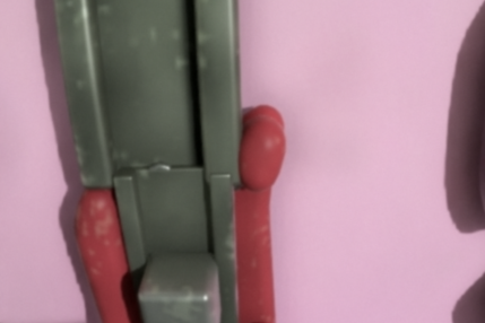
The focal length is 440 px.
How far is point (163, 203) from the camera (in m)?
0.060
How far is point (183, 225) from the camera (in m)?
0.062
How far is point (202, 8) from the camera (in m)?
0.045
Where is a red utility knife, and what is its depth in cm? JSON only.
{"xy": [139, 143], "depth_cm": 5.7}
